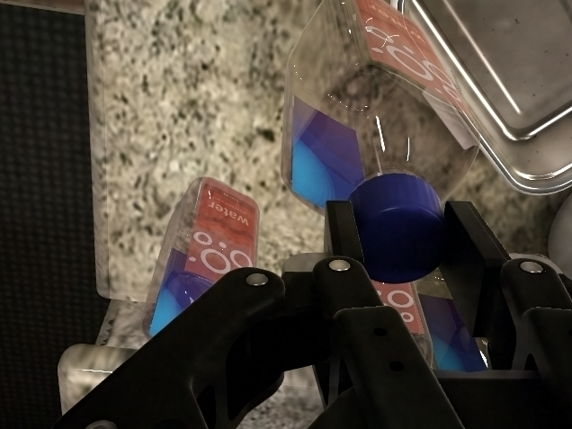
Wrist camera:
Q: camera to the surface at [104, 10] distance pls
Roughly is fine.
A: Around 37 centimetres
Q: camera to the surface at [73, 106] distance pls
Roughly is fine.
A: Around 136 centimetres
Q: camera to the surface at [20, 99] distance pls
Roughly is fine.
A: Around 135 centimetres
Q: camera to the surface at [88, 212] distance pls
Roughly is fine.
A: Around 153 centimetres
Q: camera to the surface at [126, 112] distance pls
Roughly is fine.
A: Around 41 centimetres
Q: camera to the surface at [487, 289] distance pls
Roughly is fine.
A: Around 14 centimetres
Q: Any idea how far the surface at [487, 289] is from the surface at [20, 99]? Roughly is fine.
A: Around 142 centimetres
